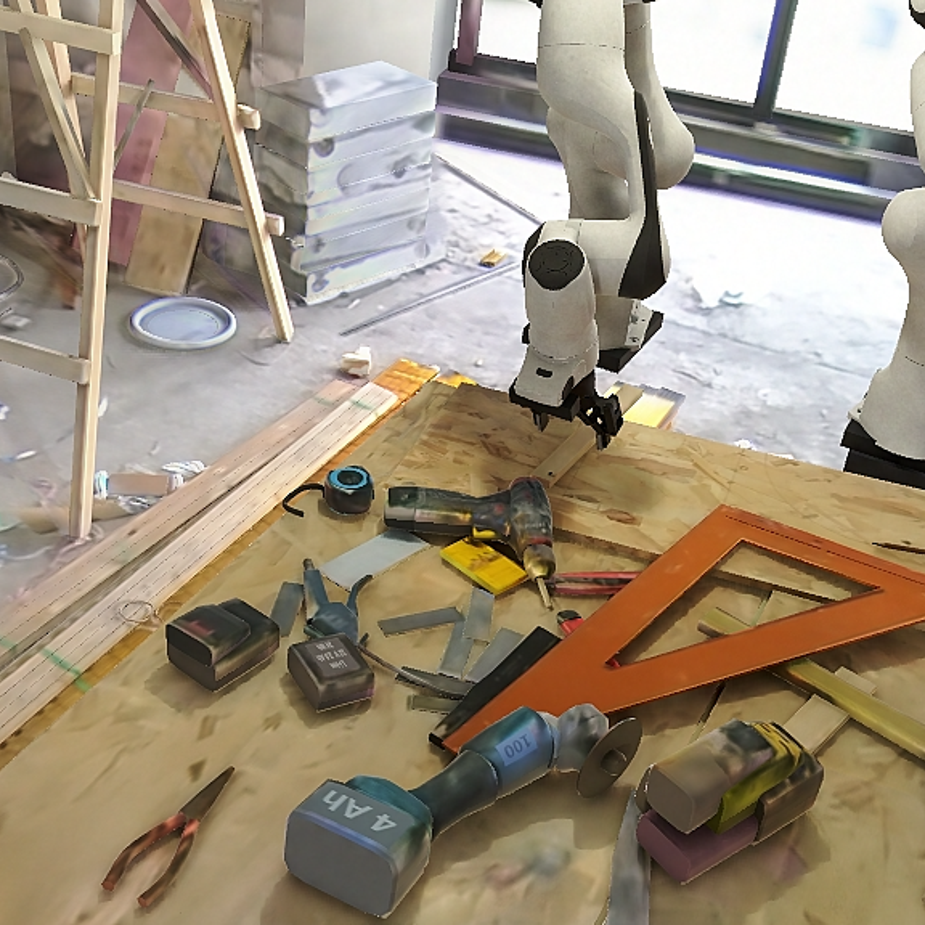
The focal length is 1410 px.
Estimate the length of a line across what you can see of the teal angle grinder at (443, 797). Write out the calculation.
Actual size ≈ 34.7 cm
Opposite edges: (301, 880), (597, 708)
Size in the image = √((597 − 301)² + (880 − 708)²) = 342 px
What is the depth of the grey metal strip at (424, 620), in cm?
176.7
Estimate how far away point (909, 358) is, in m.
2.019
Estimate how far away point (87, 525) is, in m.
3.088
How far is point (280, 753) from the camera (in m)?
1.467
